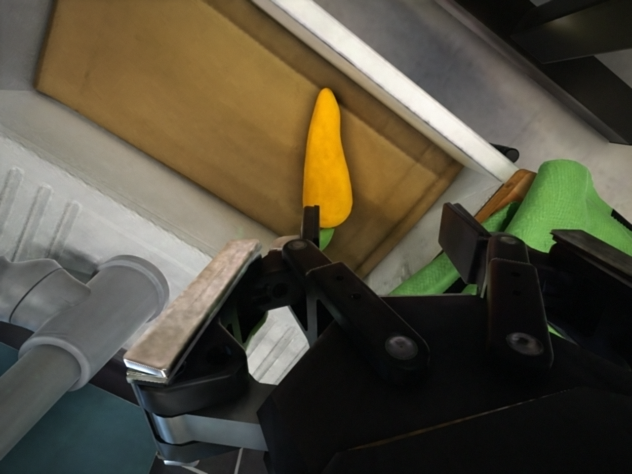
Operator: Compare the depth of the spot at (87, 302) and the toy carrot at (321, 138). Which is farther?
a. the toy carrot at (321, 138)
b. the spot at (87, 302)
Robot: a
Operator: how far is the toy carrot at (321, 138) from the gray faucet at (33, 391) in real life
a. 6.6 centimeters
b. 21.6 centimeters
c. 3.6 centimeters
d. 11.9 centimeters
Robot: b
Operator: depth from camera for the gray faucet at (33, 391)
a. 14.1 centimeters
b. 6.9 centimeters
Robot: a
